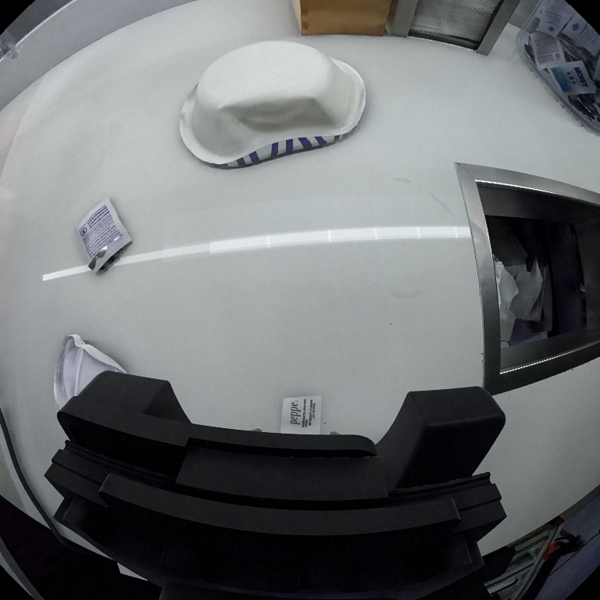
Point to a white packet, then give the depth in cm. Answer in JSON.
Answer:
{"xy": [105, 231], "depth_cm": 17.9}

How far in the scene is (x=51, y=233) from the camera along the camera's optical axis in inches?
7.48

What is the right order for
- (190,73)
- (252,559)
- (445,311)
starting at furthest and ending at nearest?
(190,73) > (445,311) > (252,559)

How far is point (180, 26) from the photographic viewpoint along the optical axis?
0.206 m

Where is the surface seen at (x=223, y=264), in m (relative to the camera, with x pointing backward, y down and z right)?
(-0.181, -0.024, -0.052)

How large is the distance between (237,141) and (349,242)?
4.38 inches

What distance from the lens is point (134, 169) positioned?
190mm

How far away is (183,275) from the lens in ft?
0.596

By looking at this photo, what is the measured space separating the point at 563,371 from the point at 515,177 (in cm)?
18.3

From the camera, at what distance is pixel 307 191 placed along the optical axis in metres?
0.183

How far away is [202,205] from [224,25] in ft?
0.848

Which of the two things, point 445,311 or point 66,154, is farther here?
point 66,154

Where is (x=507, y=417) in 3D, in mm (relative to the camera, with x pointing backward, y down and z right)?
(-166, 96, 170)

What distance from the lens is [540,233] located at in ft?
1.528

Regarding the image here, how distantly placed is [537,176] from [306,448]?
0.303 meters

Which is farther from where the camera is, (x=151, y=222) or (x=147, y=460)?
(x=151, y=222)

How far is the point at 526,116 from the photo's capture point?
0.183 m

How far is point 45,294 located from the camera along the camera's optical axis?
18.6 centimetres
